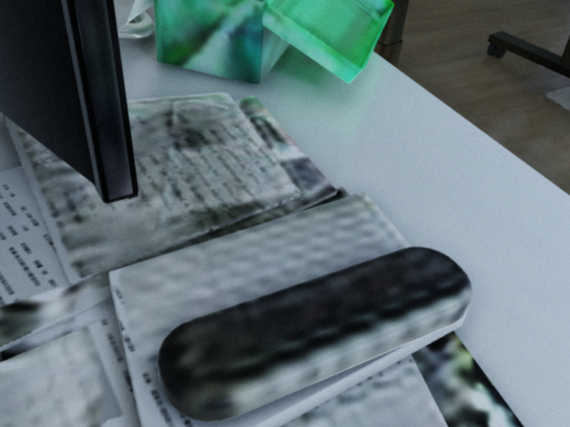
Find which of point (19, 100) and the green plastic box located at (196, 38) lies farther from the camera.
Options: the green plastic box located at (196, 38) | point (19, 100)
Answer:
the green plastic box located at (196, 38)
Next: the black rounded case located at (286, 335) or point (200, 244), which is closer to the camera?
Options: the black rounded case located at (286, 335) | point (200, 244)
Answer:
the black rounded case located at (286, 335)
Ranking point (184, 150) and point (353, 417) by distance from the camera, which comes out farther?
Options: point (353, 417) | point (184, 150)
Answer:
point (184, 150)
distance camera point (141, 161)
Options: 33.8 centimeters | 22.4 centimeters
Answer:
33.8 centimeters
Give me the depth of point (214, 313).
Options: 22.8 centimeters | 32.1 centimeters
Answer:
22.8 centimeters
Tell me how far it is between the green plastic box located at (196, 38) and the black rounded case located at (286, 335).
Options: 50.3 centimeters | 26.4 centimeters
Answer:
26.4 centimeters
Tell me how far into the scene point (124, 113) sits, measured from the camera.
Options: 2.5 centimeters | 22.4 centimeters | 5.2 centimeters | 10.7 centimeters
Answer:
22.4 centimeters
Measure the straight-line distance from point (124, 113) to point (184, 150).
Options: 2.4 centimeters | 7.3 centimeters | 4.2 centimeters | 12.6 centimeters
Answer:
12.6 centimeters
